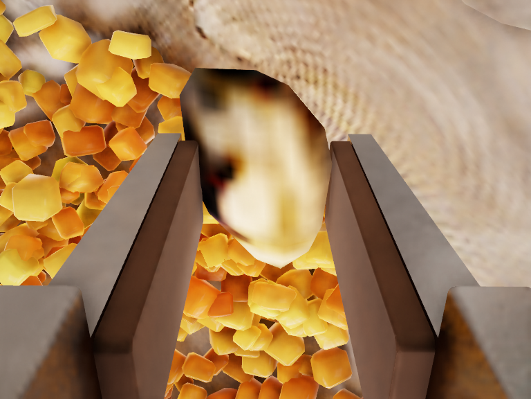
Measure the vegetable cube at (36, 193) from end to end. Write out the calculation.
Physical size ≈ 1.3 cm
Edge pixels: (35, 174), (38, 220)
Size in pixels = √((38 − 35)² + (220 − 174)²) = 46 px
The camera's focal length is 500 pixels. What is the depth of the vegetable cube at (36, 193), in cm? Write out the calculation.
Depth = focal length × physical size / size in pixels = 500 × 1.3 / 46 = 14.1 cm
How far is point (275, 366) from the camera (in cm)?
17.3
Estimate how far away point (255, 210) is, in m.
0.079
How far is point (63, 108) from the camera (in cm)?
14.3
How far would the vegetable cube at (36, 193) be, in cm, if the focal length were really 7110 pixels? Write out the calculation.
Depth = focal length × physical size / size in pixels = 7110 × 1.3 / 46 = 200.9 cm
